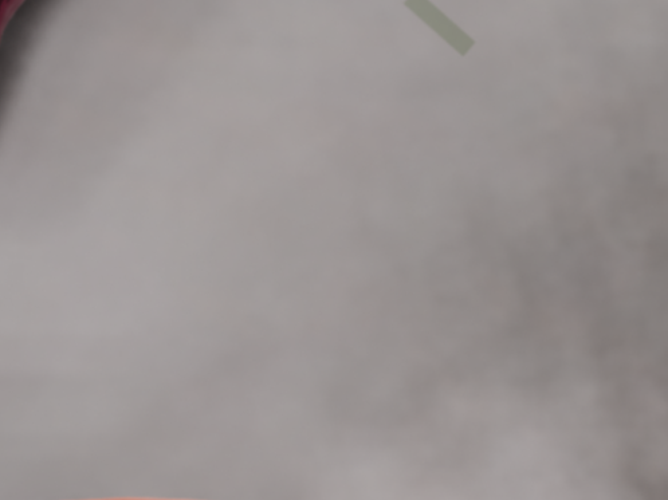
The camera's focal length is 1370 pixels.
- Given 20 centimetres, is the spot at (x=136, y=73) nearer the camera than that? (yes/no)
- yes
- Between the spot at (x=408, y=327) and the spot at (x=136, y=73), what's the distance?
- ~4.7 centimetres
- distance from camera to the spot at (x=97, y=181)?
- ~17.2 centimetres
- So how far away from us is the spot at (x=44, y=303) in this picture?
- ~17.2 centimetres
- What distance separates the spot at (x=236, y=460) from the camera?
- ~17.3 centimetres
